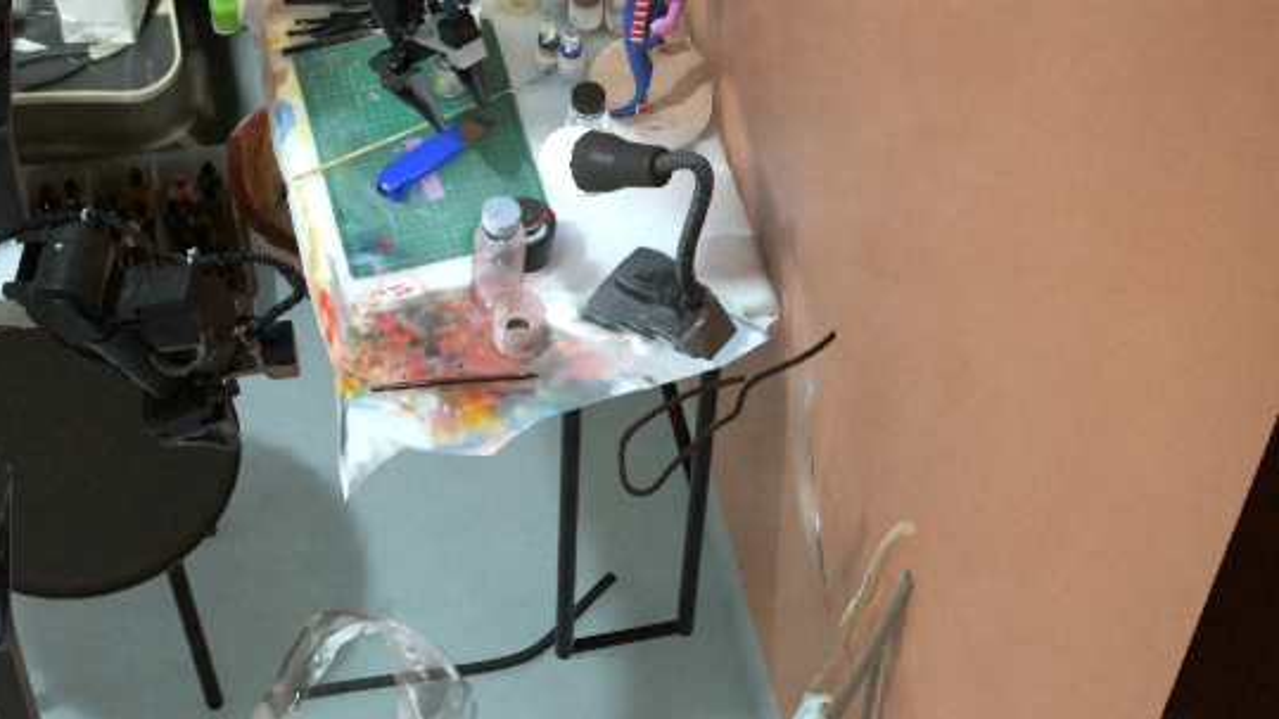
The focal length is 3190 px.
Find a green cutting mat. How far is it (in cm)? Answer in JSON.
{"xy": [430, 226], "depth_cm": 331.1}
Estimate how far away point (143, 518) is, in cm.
349.0
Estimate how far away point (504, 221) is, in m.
3.140
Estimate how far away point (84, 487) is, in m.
3.508
